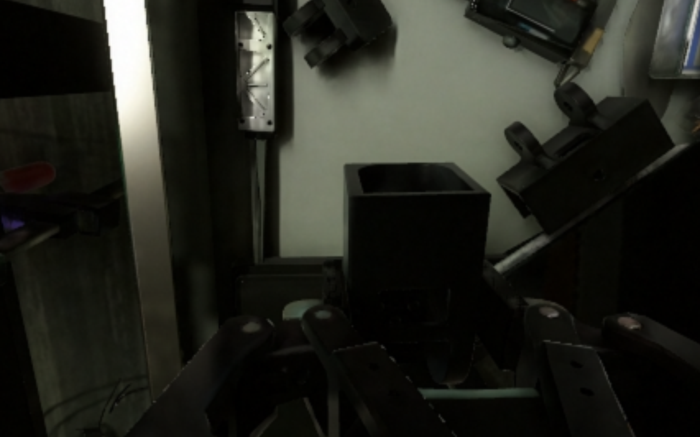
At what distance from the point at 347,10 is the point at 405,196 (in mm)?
130

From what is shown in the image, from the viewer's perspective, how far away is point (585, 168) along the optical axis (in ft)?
0.818

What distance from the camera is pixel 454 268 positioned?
0.148 meters

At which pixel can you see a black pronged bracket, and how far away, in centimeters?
(567,174), 25.0 centimeters

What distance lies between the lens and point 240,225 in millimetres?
284

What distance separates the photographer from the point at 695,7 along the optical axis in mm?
234

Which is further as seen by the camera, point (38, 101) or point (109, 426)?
point (109, 426)

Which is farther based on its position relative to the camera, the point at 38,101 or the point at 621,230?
the point at 38,101

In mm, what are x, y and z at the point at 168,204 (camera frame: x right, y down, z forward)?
(-82, -6, 203)

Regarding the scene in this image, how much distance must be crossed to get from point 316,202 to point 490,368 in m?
0.142

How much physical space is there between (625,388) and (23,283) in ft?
4.365

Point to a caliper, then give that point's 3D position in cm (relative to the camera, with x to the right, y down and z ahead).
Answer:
(552, 23), at (10.4, -10.0, 24.7)

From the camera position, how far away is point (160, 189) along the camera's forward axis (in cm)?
19.9

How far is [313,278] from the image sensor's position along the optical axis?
26.4cm

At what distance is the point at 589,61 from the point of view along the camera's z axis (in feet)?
0.861

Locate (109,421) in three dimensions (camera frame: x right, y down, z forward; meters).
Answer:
(-0.670, 0.564, 1.238)

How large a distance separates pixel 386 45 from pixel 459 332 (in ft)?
0.557

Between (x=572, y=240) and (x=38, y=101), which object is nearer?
(x=572, y=240)

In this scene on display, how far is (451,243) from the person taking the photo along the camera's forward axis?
146mm
